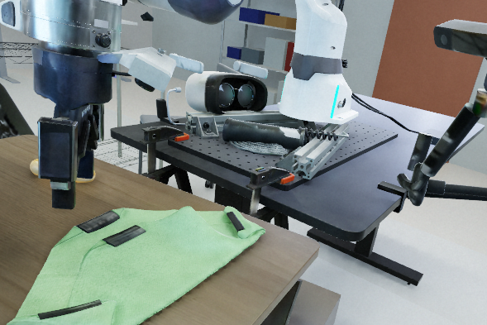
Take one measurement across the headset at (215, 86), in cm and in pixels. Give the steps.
Actual size: about 9.1 cm
Endpoints: (208, 111), (220, 72)
Size in the image = sqrt((220 - 208)^2 + (111 - 72)^2) = 41 px
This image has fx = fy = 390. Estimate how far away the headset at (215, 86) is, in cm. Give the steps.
Depth = focal length * actual size / size in the image = 390 * 9.1 / 41 = 86.6 cm
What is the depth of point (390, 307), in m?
1.60
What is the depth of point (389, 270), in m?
1.77
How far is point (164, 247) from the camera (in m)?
0.47
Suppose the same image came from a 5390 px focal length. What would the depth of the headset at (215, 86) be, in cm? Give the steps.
Depth = focal length * actual size / size in the image = 5390 * 9.1 / 41 = 1196.3 cm
